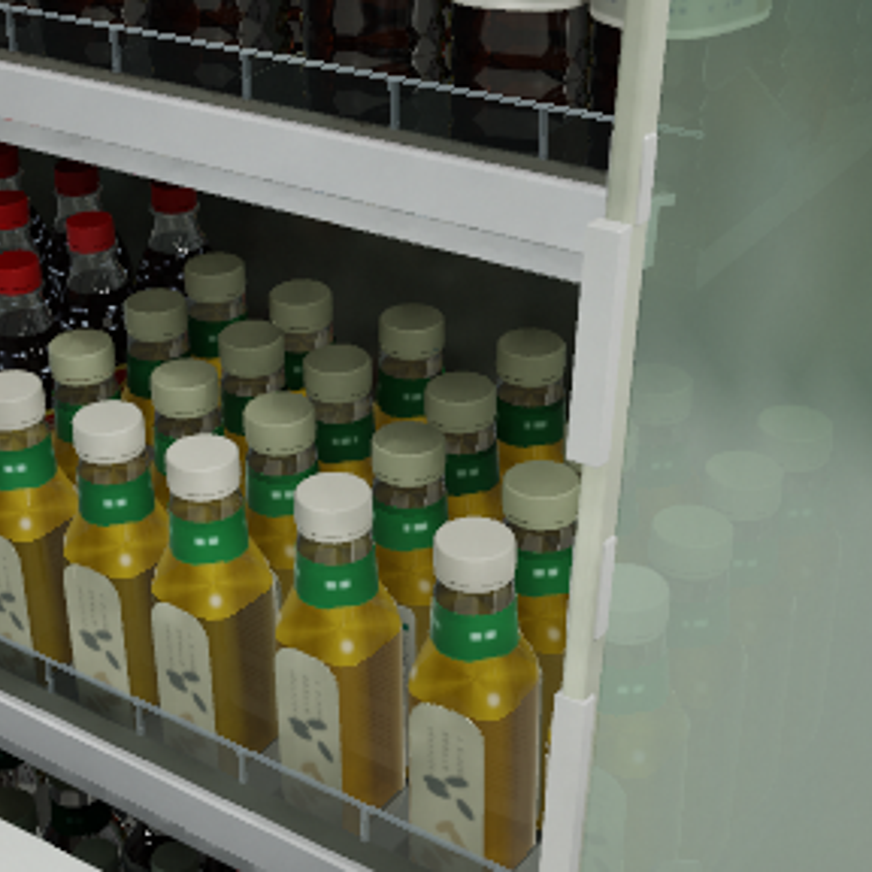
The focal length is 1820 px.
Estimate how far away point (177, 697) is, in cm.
98.2
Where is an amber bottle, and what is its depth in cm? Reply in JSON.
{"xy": [464, 682], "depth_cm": 85.2}
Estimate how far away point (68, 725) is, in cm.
101.9
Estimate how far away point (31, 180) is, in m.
1.416
